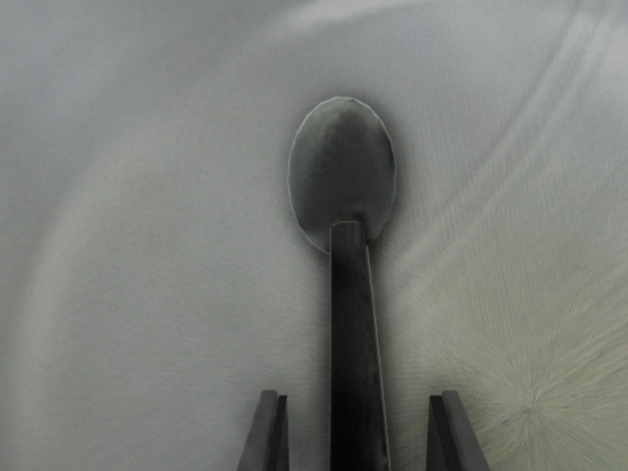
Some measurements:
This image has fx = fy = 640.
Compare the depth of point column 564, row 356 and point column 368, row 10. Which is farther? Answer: Point column 368, row 10
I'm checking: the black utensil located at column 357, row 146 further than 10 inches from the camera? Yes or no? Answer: No
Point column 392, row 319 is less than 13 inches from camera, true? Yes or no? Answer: Yes
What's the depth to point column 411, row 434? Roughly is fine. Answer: 7 inches
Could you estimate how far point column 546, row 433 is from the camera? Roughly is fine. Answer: 7 inches
